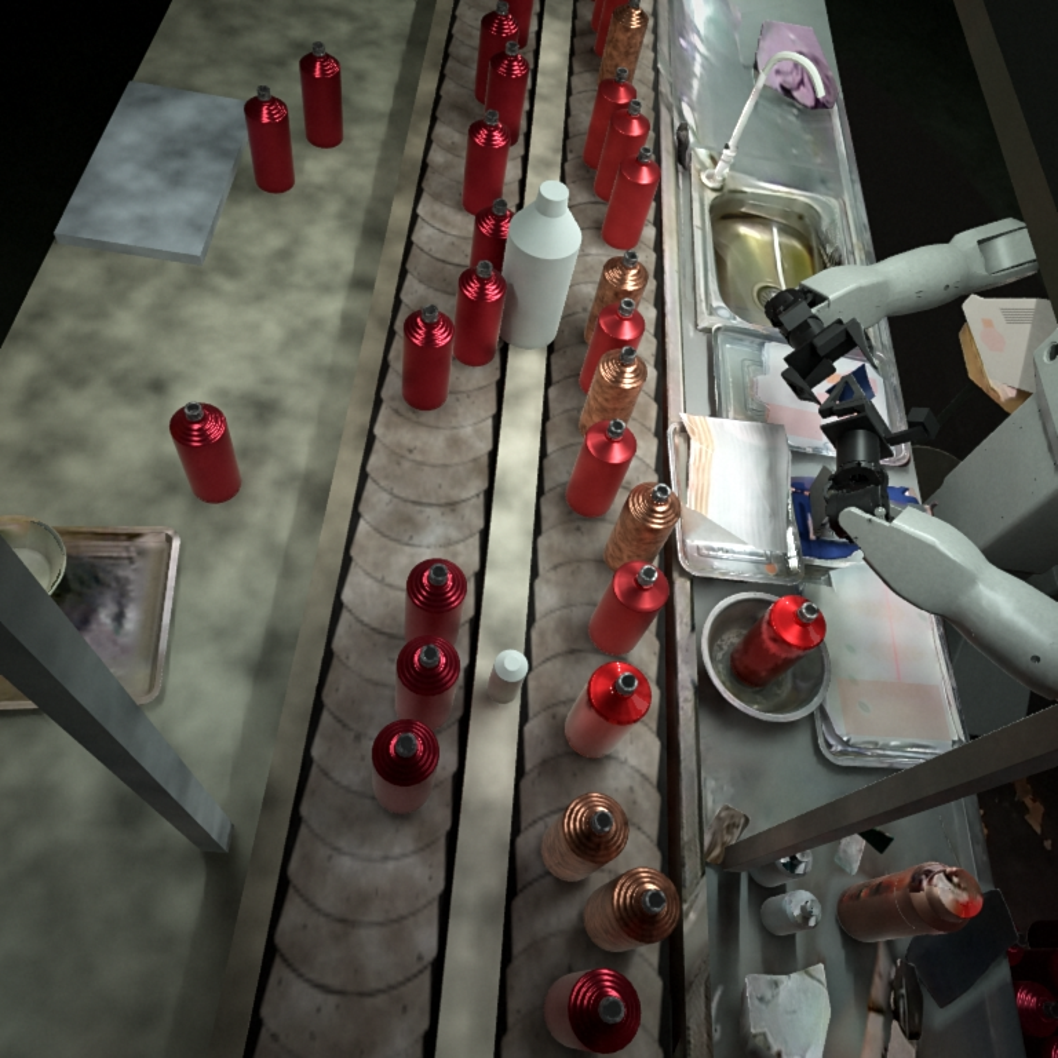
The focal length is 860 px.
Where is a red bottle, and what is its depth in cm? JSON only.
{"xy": [203, 470], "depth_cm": 128.3}
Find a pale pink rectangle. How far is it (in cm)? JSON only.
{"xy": [860, 710], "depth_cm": 132.6}
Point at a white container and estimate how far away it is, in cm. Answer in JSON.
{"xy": [537, 288], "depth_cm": 139.5}
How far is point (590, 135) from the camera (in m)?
1.77
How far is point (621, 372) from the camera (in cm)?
132.3
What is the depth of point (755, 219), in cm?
196.6
